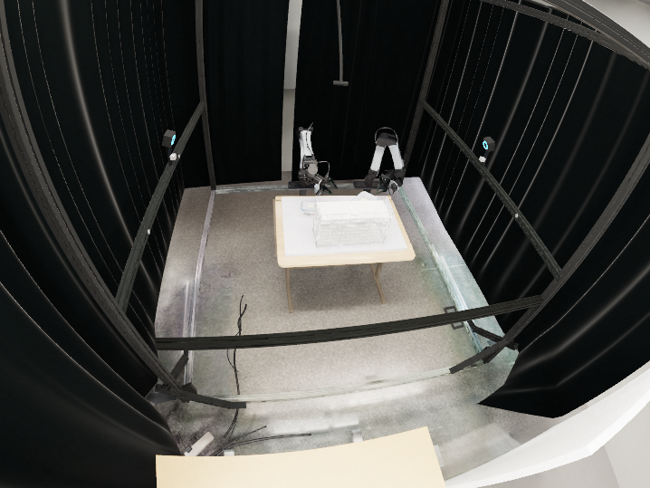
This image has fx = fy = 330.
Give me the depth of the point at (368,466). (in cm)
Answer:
89 cm
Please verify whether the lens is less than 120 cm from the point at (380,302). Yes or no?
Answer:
no
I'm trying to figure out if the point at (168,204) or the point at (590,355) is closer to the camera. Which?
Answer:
the point at (590,355)
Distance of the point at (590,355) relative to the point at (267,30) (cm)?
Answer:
296 cm
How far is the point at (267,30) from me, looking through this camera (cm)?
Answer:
213 cm
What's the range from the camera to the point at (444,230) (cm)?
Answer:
292 cm
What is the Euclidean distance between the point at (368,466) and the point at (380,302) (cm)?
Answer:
147 cm
